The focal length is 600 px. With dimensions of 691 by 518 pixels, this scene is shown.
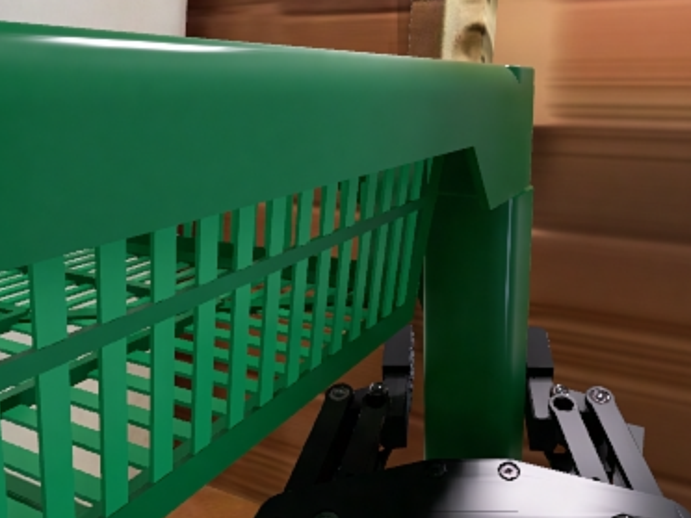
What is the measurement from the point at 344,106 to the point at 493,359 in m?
0.09

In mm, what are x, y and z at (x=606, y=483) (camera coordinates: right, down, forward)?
(56, 48, 124)

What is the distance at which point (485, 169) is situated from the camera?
0.11 m

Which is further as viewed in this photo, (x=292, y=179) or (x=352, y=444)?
(x=352, y=444)

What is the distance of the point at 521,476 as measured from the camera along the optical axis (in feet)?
0.42

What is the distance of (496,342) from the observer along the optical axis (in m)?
0.14

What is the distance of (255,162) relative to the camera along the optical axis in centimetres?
5.7

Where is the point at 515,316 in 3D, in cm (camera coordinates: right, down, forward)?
(4.1, 1.4, 14.1)

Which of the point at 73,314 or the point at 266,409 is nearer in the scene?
the point at 266,409

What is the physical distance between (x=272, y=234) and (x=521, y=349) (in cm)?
9.1

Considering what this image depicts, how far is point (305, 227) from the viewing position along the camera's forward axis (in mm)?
88

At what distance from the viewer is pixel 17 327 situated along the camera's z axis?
141 mm

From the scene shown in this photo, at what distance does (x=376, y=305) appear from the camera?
11.6cm

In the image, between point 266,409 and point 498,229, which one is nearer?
point 266,409

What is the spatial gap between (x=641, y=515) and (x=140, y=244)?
0.16 m

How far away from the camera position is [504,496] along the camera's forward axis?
0.409 ft

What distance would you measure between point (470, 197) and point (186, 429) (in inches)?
2.93
